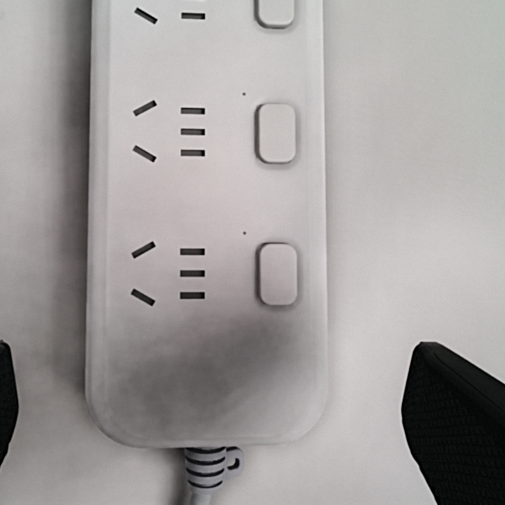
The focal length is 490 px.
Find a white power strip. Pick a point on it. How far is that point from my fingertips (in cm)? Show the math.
Where the fingertips would meet: at (212, 372), depth ≈ 11.5 cm
White power strip: at (249, 319), depth ≈ 14.4 cm
Ahead = object depth - fingertip depth = 14.4 - 11.5 = 2.9 cm
Right of the fingertips ≈ 1.2 cm
Down from the fingertips ≈ -0.6 cm
Total distance = √(ahead² + right² + down²) = √(2.9² + 1.2² + (-0.6)²) = 3.2 cm
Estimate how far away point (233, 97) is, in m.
0.149
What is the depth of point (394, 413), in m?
0.173
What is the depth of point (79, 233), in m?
0.170
